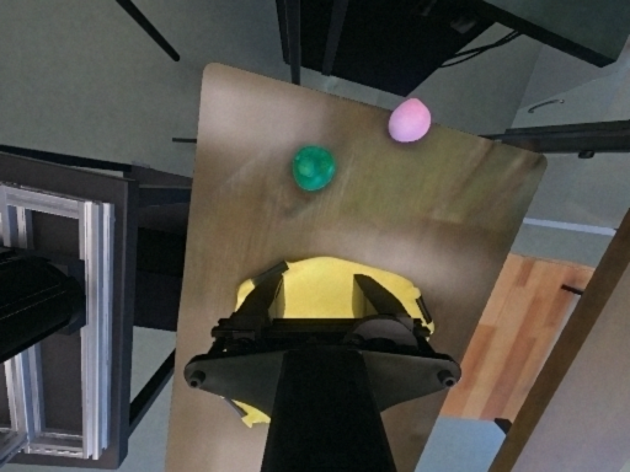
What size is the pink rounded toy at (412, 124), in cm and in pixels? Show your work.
Physical size ≈ 4.1 cm
Endpoints: (396, 108), (423, 135)
Apparent size = √((423 - 396)² + (135 - 108)²) = 38 px
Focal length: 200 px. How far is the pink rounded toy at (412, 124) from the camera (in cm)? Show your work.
Distance = focal length × physical size / apparent size = 200 × 4.1 / 38 = 21.6 cm
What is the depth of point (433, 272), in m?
0.289
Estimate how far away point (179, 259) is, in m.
0.594
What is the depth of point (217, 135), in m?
0.232
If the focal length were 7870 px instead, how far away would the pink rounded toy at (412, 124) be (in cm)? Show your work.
Distance = focal length × physical size / apparent size = 7870 × 4.1 / 38 = 849.1 cm
